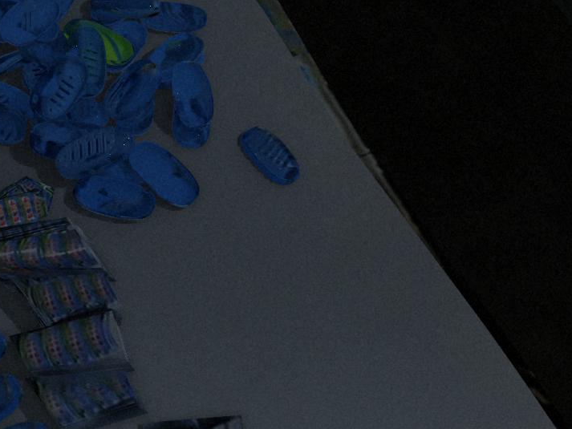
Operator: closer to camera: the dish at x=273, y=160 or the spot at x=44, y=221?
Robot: The spot at x=44, y=221.
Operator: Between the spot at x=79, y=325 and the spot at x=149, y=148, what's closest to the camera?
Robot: The spot at x=79, y=325.
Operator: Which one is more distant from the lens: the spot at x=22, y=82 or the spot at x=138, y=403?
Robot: The spot at x=22, y=82.
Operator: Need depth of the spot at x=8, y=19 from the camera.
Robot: 45.2 inches.
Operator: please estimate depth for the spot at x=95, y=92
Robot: 45.4 inches.
